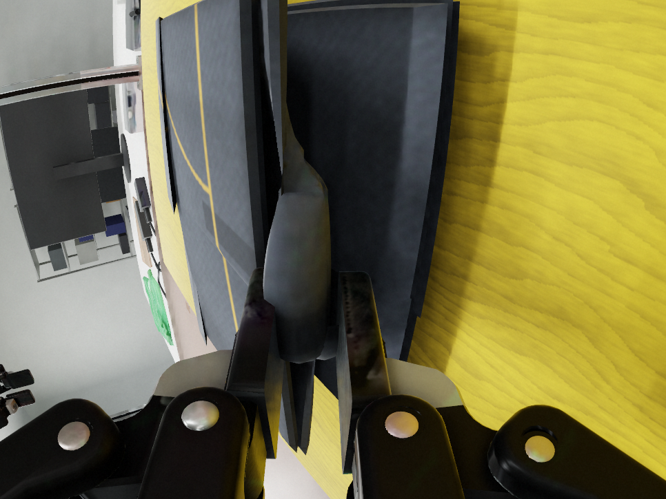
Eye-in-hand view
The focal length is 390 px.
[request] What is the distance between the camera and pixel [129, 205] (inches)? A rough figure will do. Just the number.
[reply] 62
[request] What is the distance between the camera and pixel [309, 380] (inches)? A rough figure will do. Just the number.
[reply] 5
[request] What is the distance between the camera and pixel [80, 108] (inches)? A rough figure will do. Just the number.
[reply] 46
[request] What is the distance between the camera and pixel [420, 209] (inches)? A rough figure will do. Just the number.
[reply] 3
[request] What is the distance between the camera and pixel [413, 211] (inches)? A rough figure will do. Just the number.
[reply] 3
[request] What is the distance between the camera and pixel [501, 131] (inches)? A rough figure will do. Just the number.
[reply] 3
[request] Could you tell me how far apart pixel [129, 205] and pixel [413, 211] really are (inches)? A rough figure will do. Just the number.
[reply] 69
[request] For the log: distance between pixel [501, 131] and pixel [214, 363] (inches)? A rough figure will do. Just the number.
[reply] 3
